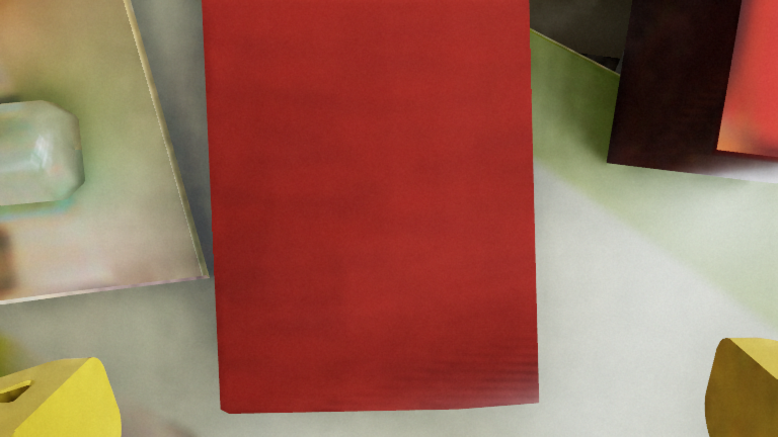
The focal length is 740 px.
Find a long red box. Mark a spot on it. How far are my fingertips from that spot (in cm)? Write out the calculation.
Where the fingertips would meet: pixel (408, 370), depth ≈ 9.8 cm
Long red box: pixel (416, 135), depth ≈ 11.9 cm
Ahead = object depth − fingertip depth = 11.9 − 9.8 = 2.1 cm
Right of the fingertips ≈ 0.2 cm
Down from the fingertips ≈ -3.3 cm
Straight-line distance = √(ahead² + right² + down²) = √(2.1² + 0.2² + (-3.3)²) = 3.9 cm
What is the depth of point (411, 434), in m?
0.150
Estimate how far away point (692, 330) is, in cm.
14.9
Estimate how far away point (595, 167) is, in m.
0.148
